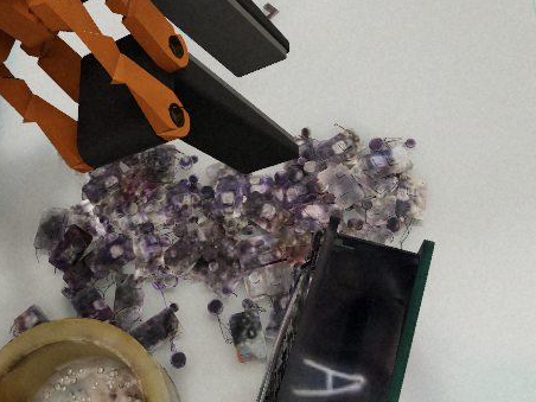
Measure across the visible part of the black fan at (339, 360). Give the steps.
Physical size ~ 4.4 cm
Edges: (273, 344), (404, 377)
Apparent size = sqrt((404 - 273)**2 + (377 - 344)**2) = 135 px
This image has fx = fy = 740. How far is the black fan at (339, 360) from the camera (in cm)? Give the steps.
Depth = focal length * physical size / apparent size = 740 * 4.4 / 135 = 24.1 cm
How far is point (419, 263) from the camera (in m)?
0.254
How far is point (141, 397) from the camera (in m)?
0.361
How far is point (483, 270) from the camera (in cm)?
37.0
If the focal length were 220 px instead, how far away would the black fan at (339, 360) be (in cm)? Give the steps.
Depth = focal length * physical size / apparent size = 220 * 4.4 / 135 = 7.2 cm
